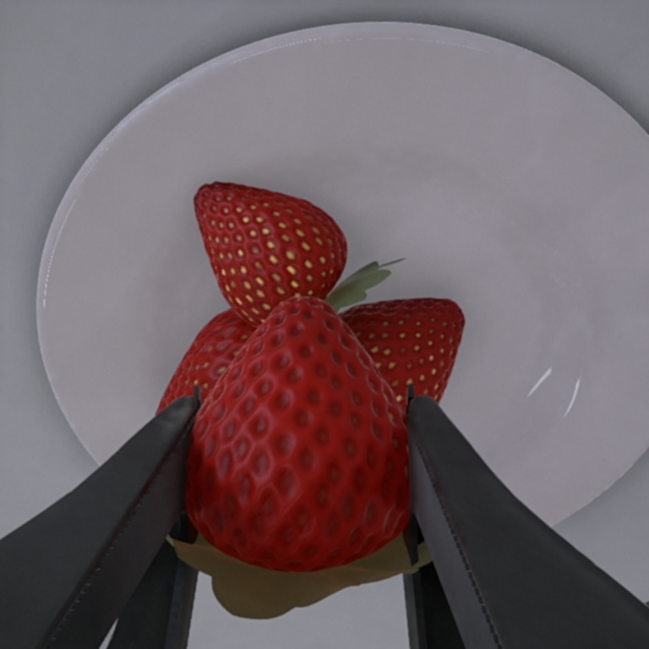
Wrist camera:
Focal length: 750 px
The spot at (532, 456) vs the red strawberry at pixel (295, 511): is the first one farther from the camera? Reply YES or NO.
YES
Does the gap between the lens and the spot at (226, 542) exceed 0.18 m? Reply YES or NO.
NO
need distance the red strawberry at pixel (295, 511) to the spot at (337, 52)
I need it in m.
Approx. 0.087 m
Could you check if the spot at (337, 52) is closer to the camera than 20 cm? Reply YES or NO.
YES
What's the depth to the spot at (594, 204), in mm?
Approx. 157 mm
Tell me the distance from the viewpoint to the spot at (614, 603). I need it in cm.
Approx. 6.4 cm
